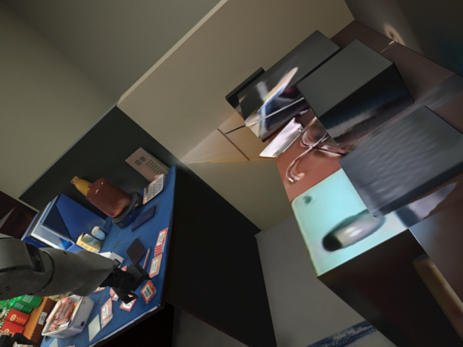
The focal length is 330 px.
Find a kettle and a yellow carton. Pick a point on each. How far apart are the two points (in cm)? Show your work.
Kettle: at (109, 202), depth ≈ 161.1 cm
Yellow carton: at (86, 240), depth ≈ 168.5 cm
Offset across the image ≈ 25.1 cm
Depth offset = 168.5 - 161.1 = 7.4 cm
Total distance = sqrt(offset across the image^2 + depth offset^2) = sqrt(25.1^2 + 7.4^2) = 26.2 cm
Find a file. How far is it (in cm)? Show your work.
Pixel: (49, 220)
Edge pixels: (43, 224), (63, 219)
Apparent size = sqrt((63 - 43)^2 + (224 - 219)^2) = 21 px
Real size ≈ 10.9 cm
Depth = focal length * real size / apparent size = 330 * 10.9 / 21 = 171.3 cm
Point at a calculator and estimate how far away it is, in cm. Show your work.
Pixel: (158, 185)
Edge pixels: (143, 198), (166, 180)
Apparent size = sqrt((166 - 143)^2 + (198 - 180)^2) = 29 px
Real size ≈ 15.5 cm
Depth = focal length * real size / apparent size = 330 * 15.5 / 29 = 176.4 cm
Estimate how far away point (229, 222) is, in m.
1.957
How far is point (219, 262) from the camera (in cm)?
161.0
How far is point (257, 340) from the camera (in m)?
1.475
